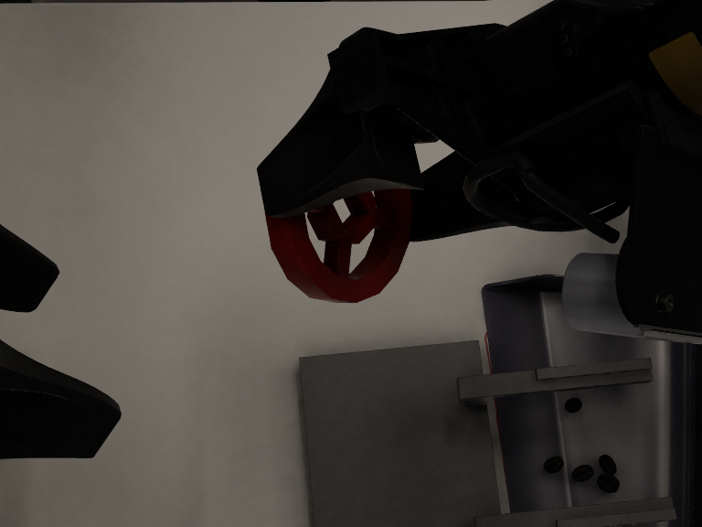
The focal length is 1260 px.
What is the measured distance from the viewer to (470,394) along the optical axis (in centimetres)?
64.5

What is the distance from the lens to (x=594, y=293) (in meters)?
0.389

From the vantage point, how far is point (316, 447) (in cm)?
66.9

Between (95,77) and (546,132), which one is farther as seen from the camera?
(95,77)

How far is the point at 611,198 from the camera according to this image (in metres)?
0.423

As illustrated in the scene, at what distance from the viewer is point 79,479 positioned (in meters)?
0.676

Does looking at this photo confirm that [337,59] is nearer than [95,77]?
Yes

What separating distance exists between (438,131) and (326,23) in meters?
0.360

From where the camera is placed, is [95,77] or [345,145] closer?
[345,145]

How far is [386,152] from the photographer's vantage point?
16.01 inches

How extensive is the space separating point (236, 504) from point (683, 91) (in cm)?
37.7

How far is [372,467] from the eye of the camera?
2.190 feet

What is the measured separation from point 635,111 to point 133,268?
385 millimetres

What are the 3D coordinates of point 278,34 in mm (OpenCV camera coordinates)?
(-43, -134, 741)

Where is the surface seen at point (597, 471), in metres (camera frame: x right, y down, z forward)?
(0.133, 0.112, 0.680)

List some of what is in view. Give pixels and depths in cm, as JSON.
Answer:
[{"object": "handwheel", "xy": [287, 230], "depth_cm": 46.5}, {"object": "grey stand", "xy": [435, 462], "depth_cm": 66.9}]

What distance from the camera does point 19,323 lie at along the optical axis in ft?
2.284

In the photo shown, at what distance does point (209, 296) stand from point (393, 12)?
0.201 m
